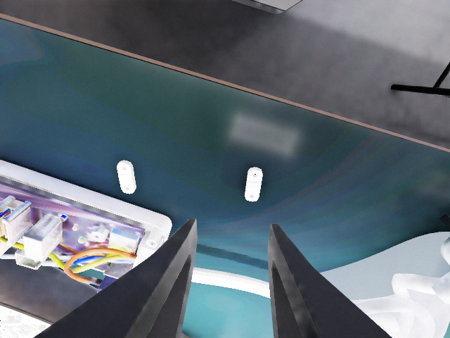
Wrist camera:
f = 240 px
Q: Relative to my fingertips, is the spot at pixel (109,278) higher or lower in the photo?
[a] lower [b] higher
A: [a] lower
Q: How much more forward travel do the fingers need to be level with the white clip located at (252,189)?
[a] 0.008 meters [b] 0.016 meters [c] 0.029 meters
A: [c] 0.029 meters
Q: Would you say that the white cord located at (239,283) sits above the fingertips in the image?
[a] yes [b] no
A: [b] no
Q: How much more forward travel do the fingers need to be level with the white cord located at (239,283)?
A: 0.014 meters.
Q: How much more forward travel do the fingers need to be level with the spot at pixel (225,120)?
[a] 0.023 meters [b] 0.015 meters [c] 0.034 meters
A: [c] 0.034 meters
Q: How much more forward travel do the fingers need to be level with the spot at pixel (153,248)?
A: 0.015 meters.
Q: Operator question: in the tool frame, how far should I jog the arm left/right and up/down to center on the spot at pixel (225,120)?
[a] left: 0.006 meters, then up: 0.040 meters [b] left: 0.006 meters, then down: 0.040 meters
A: [a] left: 0.006 meters, then up: 0.040 meters
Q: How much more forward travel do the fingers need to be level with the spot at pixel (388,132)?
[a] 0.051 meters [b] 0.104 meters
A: [a] 0.051 meters
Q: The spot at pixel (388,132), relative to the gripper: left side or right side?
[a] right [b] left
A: [a] right
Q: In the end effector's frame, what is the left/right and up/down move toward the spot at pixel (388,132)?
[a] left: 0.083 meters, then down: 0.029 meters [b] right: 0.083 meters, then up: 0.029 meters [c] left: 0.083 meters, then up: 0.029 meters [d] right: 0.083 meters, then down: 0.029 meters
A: [b] right: 0.083 meters, then up: 0.029 meters
